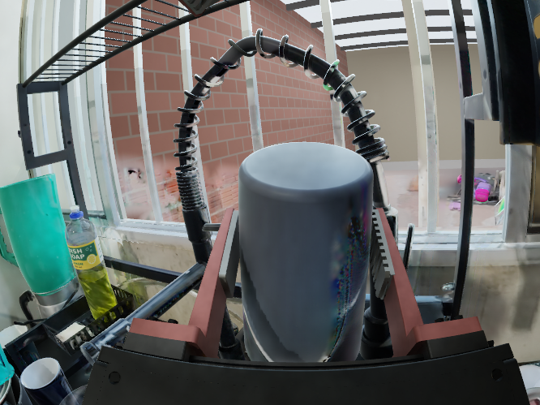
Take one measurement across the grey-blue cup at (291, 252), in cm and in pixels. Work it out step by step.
Actual span: about 5.8 cm
Endpoints: (240, 252), (369, 252)
Span in the image = 369 - 240 = 129 px
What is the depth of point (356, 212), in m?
0.114
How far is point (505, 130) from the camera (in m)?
0.162
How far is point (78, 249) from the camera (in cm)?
39.9
